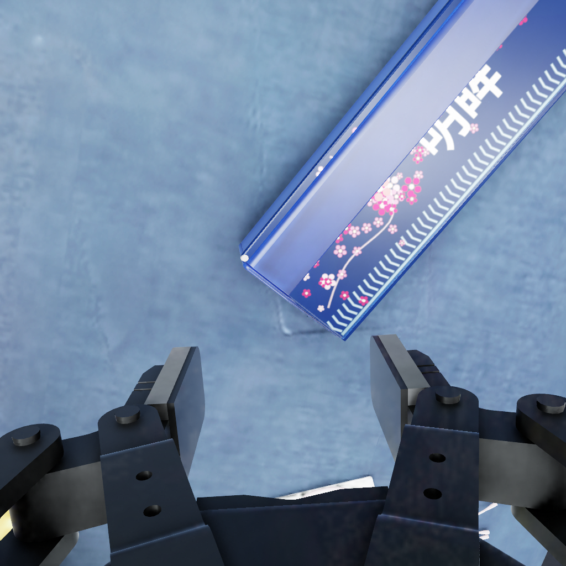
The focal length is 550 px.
Can you tell how far the blue box at <419, 127> is from the camera in millimetres? Answer: 202 mm.
Which one's further back, point <342, 155> or point <136, 365>? Answer: Point <136, 365>.
Taking depth into account, what's the distance between point <390, 535> and the blue box at <419, 127> in millimetres? Answer: 165 mm.
Tell me the distance from the camera to point <30, 110>. In millimetres, please. Answer: 217 mm.
What is the depth value of point <79, 274> in millimetres? Answer: 238 mm.
What's the distance to point <390, 535> from the camera position in millimetres? Answer: 66 mm.
Depth reading at point <422, 464> in millimetres? Answer: 83 mm.
Checking: how far is point <507, 276> from my camera right now in millimetres? Answer: 264 mm.
